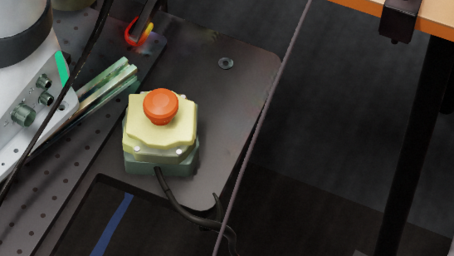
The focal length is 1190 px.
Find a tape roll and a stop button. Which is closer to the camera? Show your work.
Tape roll: at (70, 3), depth ~ 152.2 cm
Stop button: at (152, 117), depth ~ 134.4 cm
Compare the depths: 134.4 < 152.2
Closer to the camera: stop button
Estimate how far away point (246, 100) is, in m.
1.459
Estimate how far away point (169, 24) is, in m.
1.537
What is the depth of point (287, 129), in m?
2.450
